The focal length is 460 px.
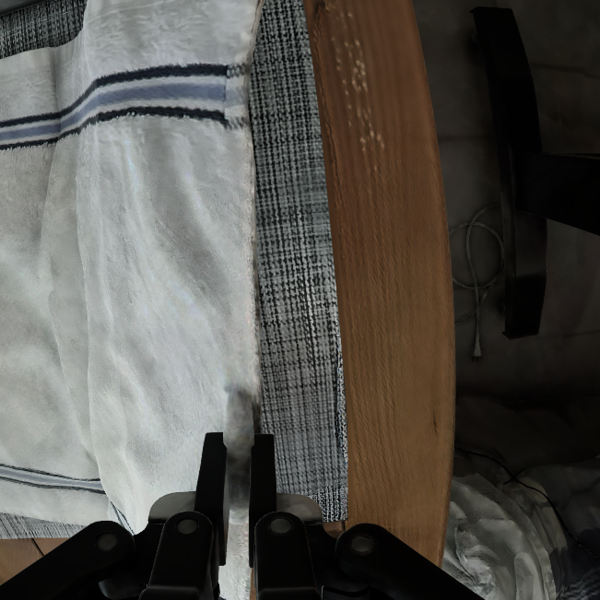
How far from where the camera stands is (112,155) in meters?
0.152

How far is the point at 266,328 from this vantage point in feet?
0.842

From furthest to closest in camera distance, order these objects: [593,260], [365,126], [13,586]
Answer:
[593,260] > [365,126] > [13,586]

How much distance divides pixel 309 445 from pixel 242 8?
9.65 inches

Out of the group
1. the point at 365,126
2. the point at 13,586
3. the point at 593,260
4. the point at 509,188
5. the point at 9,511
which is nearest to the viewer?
the point at 13,586

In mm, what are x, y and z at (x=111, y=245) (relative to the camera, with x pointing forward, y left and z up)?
(163, 70, 22)

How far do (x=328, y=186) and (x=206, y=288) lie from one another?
120 mm

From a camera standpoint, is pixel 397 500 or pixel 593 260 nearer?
pixel 397 500

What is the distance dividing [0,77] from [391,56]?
204mm

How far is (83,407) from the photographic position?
23.7cm

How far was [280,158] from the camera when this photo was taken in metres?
0.229

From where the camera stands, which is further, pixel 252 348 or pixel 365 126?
pixel 365 126

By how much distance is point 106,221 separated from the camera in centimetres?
16.1

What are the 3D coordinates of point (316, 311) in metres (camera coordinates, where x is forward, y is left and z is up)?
(0.256, -0.009, -0.007)

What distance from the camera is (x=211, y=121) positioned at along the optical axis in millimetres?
123

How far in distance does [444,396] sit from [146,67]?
246 millimetres

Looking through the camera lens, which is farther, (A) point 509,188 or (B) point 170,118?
(A) point 509,188

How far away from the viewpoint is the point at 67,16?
0.640ft

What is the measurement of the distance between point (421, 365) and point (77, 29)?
0.901 feet

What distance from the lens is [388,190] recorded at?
0.788 ft

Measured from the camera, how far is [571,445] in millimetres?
750

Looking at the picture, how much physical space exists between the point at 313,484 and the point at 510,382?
873 millimetres

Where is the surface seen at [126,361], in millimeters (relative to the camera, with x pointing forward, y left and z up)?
(177, 70, -24)
